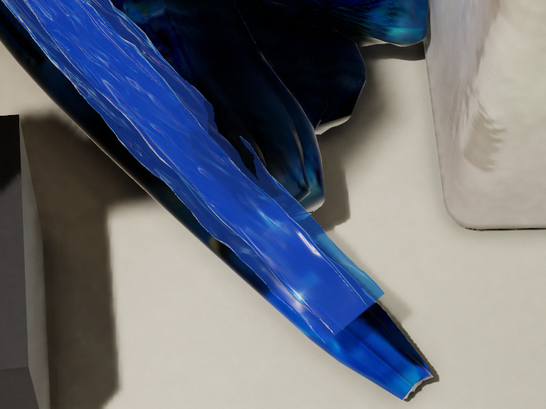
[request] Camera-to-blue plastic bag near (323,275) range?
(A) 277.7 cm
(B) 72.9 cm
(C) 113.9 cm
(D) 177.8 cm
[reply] (B)
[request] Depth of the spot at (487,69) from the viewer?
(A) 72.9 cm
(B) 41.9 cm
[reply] (A)
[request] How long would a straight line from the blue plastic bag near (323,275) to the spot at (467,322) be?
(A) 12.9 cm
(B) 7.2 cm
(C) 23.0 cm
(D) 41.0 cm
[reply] (A)
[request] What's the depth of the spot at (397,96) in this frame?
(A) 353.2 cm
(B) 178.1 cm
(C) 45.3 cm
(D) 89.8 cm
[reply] (D)
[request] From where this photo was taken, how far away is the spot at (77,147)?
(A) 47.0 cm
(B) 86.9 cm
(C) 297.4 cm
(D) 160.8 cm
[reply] (B)
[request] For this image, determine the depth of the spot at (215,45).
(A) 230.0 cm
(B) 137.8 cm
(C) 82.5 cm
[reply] (C)
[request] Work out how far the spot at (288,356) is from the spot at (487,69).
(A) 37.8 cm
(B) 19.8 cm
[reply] (B)
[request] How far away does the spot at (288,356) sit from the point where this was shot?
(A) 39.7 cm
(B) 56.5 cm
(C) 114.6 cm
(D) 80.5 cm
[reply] (D)
